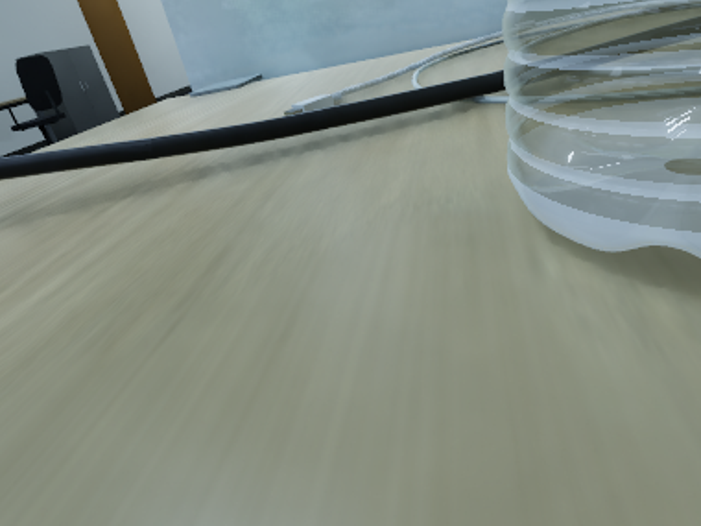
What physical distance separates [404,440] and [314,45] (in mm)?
430

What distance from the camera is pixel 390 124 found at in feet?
0.554

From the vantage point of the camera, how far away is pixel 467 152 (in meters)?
0.125

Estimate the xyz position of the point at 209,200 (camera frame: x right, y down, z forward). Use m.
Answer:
(-0.046, -0.022, 0.135)

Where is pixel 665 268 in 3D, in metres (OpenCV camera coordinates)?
(0.049, 0.000, 0.067)

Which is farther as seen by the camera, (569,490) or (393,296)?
(393,296)

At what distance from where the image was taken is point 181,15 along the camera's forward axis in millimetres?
412

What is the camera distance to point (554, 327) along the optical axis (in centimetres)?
6.2

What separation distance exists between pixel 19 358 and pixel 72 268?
36 millimetres

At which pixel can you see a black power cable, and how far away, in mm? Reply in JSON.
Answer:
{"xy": [76, 159], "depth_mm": 154}

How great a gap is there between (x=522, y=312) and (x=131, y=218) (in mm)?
121

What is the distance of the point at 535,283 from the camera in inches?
2.76

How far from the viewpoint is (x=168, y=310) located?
8.5 cm

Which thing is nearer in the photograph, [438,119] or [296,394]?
[296,394]

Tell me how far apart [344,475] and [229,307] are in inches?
1.63

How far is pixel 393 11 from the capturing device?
0.372 metres

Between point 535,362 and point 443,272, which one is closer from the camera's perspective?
point 535,362

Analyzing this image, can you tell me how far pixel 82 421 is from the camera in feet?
0.215
